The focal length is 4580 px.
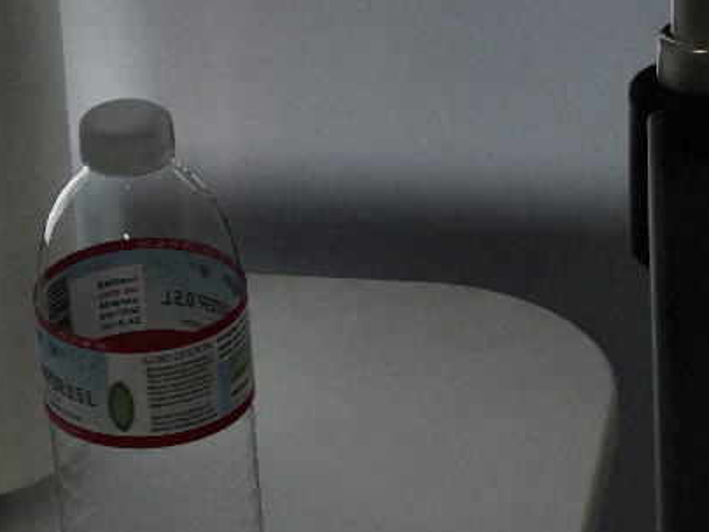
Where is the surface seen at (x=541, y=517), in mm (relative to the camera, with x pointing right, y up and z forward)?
(62, -83, 1511)

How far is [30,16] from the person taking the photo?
1443 millimetres

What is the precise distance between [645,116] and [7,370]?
0.710 meters

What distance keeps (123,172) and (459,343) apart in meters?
0.300

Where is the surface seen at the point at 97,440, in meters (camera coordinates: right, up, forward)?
(-0.077, -0.052, 1.366)

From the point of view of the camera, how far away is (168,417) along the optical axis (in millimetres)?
1359

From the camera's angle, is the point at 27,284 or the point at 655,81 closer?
the point at 655,81

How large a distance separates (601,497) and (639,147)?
0.746m

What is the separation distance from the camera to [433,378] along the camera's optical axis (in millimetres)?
1593

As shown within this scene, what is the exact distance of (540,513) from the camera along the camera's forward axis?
59.57 inches

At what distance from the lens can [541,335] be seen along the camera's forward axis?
1617mm

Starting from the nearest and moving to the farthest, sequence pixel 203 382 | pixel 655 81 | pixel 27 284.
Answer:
1. pixel 655 81
2. pixel 203 382
3. pixel 27 284

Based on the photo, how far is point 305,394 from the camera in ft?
5.208

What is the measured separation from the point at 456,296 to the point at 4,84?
0.848ft

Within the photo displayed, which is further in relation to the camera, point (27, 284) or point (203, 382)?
point (27, 284)

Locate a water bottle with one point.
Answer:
(142,480)

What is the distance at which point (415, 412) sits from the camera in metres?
1.574

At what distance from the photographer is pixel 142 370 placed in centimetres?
135.0
